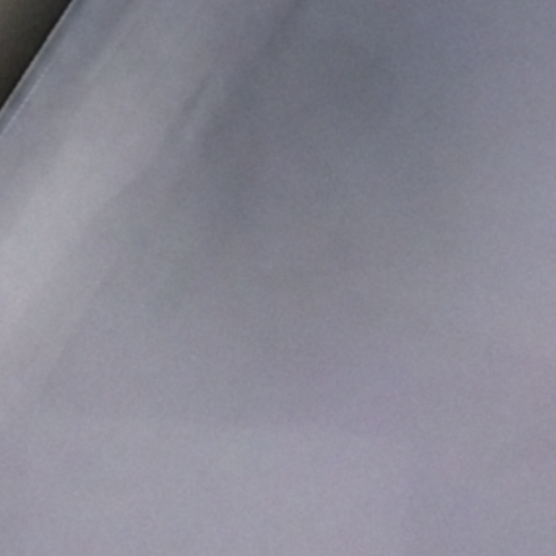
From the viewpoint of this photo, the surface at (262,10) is 6 inches away.
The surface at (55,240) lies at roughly 6 inches from the camera.
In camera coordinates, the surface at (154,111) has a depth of 6 inches.
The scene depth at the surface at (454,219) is 6 inches.
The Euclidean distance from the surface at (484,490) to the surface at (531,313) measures 1 inch.
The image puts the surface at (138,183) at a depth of 6 inches.
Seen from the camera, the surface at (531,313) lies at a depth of 6 inches.
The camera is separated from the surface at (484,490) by 6 inches.
